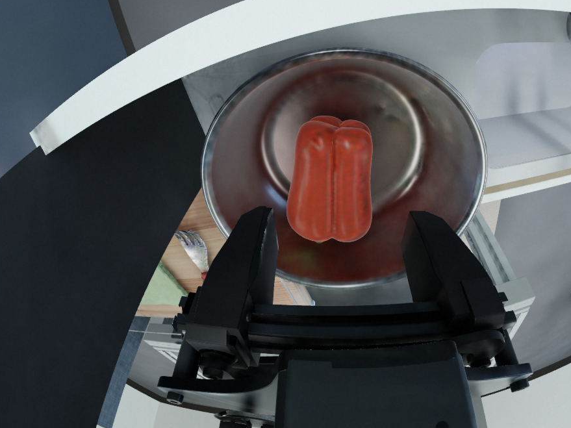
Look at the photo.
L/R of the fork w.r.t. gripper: left
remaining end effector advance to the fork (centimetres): 8
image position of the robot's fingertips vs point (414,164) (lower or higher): lower
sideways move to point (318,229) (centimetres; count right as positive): -1
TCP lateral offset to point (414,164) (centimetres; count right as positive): 4
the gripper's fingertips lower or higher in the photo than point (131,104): lower
